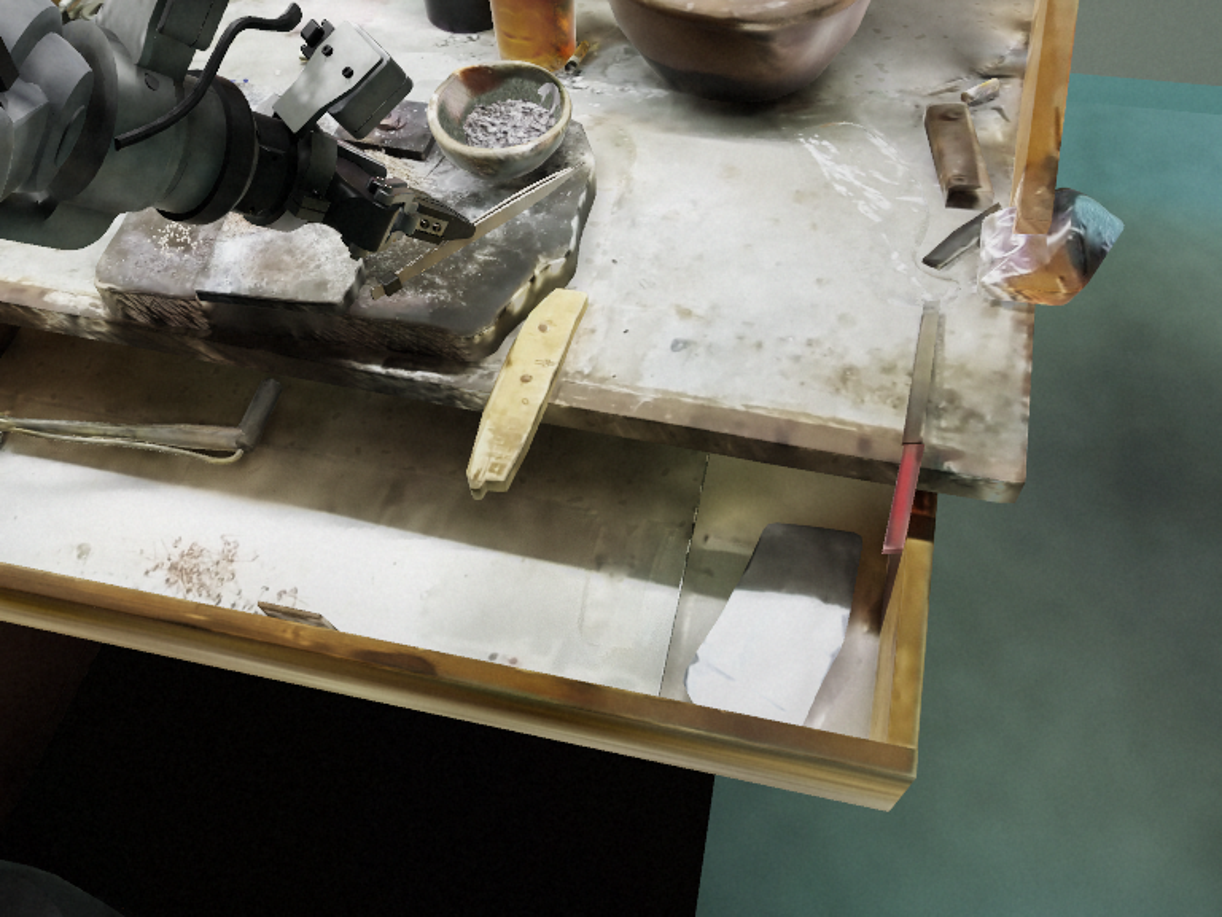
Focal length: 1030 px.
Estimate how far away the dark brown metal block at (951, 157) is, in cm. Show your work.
True size ~ 3.3 cm
Endpoints: (934, 162), (981, 150)
Size in pixels = sqrt((981 - 934)**2 + (162 - 150)**2) = 49 px
Depth = focal length * true size / size in pixels = 1030 * 3.3 / 49 = 69.4 cm
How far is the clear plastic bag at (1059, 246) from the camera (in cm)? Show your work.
True size ~ 8.1 cm
Endpoints: (980, 239), (1109, 251)
Size in pixels = sqrt((1109 - 980)**2 + (251 - 239)**2) = 130 px
Depth = focal length * true size / size in pixels = 1030 * 8.1 / 130 = 64.2 cm
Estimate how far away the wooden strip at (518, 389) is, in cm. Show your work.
True size ~ 3.7 cm
Endpoints: (494, 380), (547, 402)
Size in pixels = sqrt((547 - 494)**2 + (402 - 380)**2) = 57 px
Depth = focal length * true size / size in pixels = 1030 * 3.7 / 57 = 66.9 cm
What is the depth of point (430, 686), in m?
0.614
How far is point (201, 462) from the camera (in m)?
0.769
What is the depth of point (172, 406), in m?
0.797
